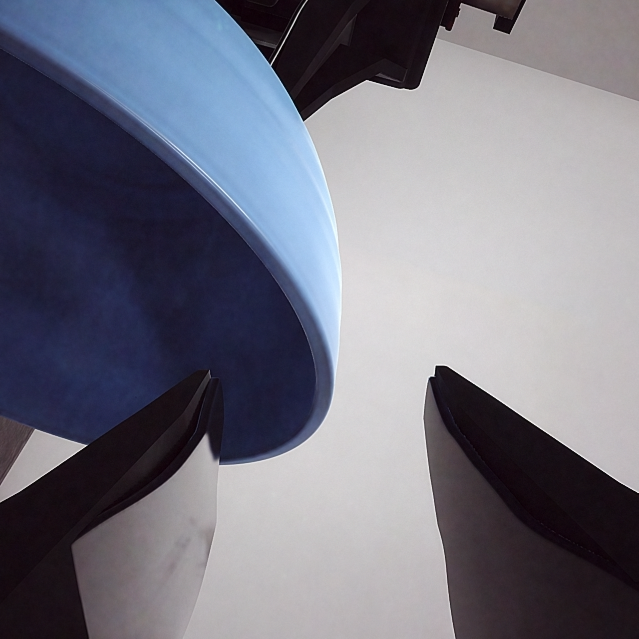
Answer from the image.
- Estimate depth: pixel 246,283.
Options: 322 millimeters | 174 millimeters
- 174 millimeters
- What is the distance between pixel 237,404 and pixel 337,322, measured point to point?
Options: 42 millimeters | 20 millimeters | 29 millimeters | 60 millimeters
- 60 millimeters
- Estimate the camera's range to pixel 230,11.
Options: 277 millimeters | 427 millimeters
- 277 millimeters
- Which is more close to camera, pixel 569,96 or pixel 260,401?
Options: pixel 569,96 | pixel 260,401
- pixel 260,401
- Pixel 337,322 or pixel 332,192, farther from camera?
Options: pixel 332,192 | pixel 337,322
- pixel 332,192
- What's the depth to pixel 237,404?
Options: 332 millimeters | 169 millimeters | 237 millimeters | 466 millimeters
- 169 millimeters
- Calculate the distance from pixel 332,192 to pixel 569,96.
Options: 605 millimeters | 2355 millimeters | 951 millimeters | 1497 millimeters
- 605 millimeters
